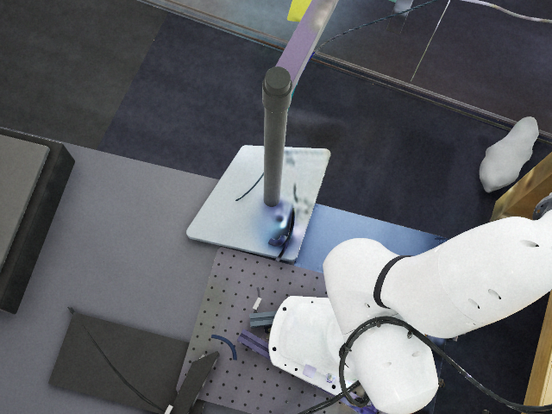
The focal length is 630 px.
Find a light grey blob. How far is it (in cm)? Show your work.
Position in the image: (502, 168)
Edges: (492, 144), (522, 164)
Span in the image = √((522 - 492)² + (164 - 144)²) = 36 px
Actual span ≈ 12.1 cm
Distance from the camera = focal length × actual span / span in the image = 630 × 12.1 / 36 = 211.8 cm
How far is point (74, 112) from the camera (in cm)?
220.8
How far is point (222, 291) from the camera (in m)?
1.284
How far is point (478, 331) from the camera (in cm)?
201.7
